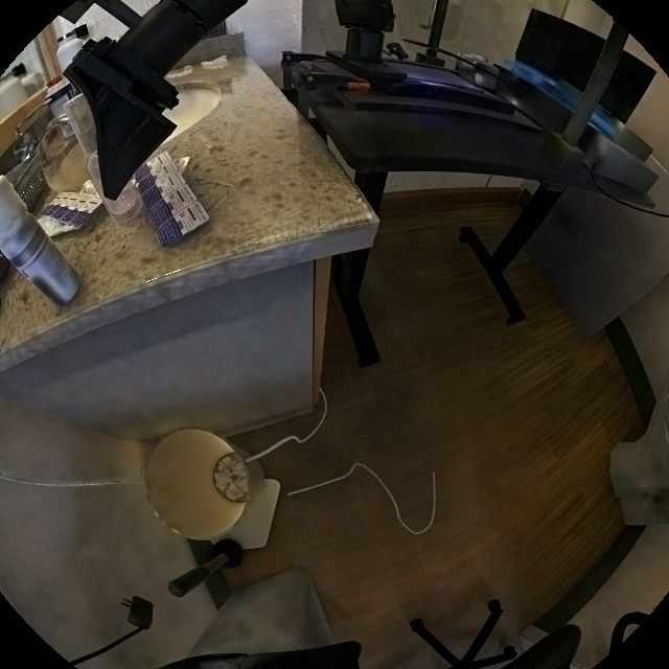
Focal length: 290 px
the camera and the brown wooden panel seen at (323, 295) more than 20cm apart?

yes

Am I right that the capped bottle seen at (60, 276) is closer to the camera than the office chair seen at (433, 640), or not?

yes

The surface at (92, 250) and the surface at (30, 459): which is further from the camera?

surface at (30, 459)

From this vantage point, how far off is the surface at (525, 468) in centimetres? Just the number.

95.4

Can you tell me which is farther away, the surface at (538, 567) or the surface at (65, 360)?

surface at (538, 567)

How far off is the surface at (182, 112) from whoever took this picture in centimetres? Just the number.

47.5

